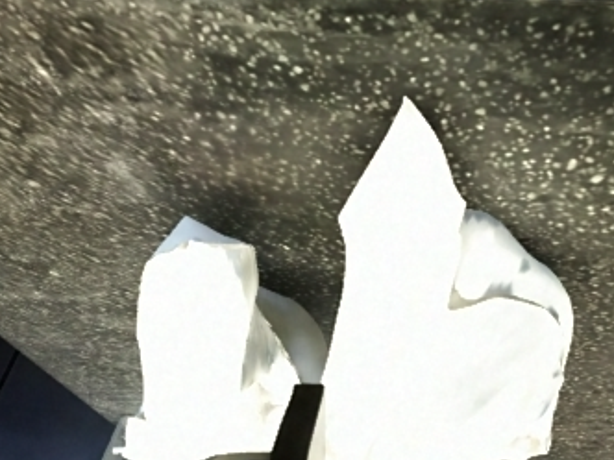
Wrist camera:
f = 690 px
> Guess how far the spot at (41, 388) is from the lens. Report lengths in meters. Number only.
0.853
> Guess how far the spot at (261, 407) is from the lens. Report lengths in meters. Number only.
0.283
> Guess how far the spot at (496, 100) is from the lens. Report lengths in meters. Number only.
0.192
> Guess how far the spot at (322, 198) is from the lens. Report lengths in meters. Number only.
0.254
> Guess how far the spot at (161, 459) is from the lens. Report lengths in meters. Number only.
0.298
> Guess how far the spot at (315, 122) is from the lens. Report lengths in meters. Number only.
0.220
